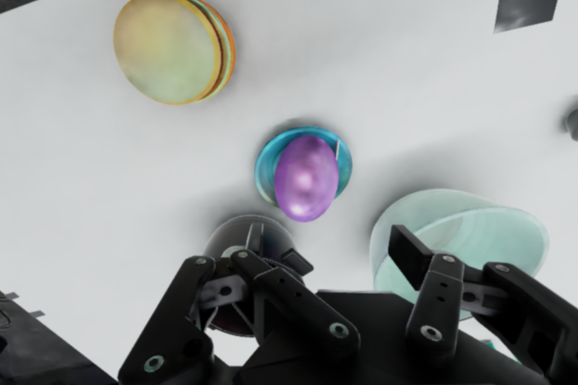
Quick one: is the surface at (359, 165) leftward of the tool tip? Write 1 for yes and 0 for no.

0

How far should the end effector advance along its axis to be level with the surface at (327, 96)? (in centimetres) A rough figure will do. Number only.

9

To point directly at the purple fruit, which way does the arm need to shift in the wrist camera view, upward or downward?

up

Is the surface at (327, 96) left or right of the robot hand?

right

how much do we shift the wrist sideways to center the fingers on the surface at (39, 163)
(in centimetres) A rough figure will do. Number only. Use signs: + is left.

+27

